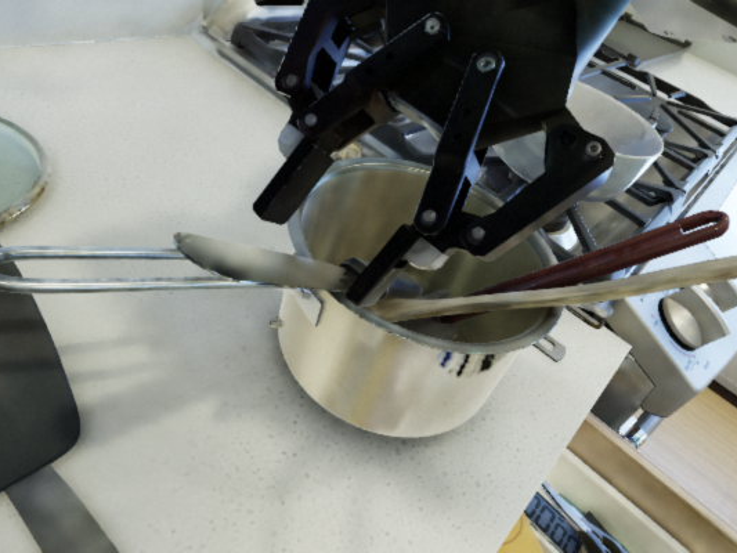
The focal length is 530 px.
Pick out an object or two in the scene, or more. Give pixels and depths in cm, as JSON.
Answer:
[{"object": "red handled utensil", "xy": [563, 278], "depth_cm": 30.8}, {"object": "silver saucepan", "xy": [353, 362], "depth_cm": 28.4}, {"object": "light wooden utensil", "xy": [712, 267], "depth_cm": 25.9}, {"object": "cast iron stove grate", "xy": [692, 101], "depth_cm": 99.5}]

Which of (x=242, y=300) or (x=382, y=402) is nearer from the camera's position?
(x=382, y=402)

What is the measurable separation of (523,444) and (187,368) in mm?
223

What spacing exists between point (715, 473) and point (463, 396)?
5.656 ft

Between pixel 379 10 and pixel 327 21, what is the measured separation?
23 mm

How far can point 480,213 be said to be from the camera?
1.237ft

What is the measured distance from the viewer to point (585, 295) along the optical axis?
28.1 centimetres

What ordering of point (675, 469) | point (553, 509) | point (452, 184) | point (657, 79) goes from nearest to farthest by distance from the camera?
point (452, 184)
point (553, 509)
point (657, 79)
point (675, 469)

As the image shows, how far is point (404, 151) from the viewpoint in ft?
1.765

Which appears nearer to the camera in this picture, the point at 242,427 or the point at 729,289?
the point at 242,427

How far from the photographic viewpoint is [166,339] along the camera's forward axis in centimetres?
34.1

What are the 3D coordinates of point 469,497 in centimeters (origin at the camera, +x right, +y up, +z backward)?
(6.0, -13.1, -31.5)

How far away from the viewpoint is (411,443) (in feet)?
1.088

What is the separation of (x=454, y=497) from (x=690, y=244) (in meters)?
0.197

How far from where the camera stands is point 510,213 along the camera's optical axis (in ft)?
0.608

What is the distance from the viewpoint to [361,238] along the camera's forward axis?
1.335 feet

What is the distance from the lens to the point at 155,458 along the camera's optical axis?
285mm

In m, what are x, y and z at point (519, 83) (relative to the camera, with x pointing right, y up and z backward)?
(0.054, 0.069, -0.189)
